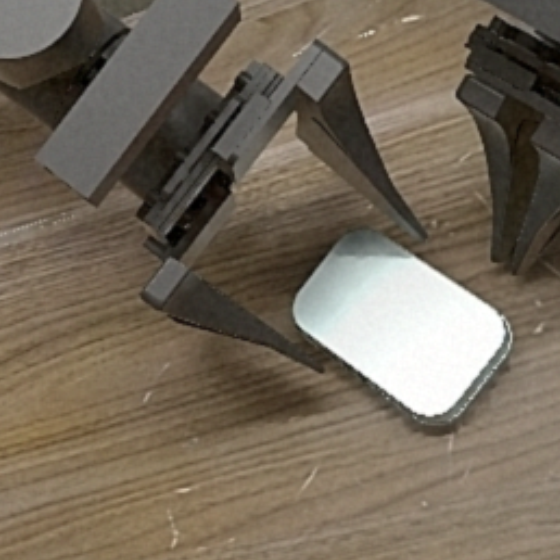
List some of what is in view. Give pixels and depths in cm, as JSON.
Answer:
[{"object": "small tin can", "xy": [348, 309], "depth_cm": 62.9}]

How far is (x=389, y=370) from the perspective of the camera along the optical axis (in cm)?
61.3

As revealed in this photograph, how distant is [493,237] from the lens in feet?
2.01

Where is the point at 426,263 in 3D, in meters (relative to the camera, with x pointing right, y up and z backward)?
(0.068, 0.007, -0.625)

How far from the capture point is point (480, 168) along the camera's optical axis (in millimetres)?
655

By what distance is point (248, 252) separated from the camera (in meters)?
0.68

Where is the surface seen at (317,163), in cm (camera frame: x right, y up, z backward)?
(1.9, 5.9, -68.3)

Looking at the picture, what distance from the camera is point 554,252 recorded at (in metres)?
0.63

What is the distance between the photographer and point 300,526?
62.5cm

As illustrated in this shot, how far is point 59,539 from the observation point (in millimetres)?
660

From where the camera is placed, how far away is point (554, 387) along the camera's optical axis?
2.004 ft
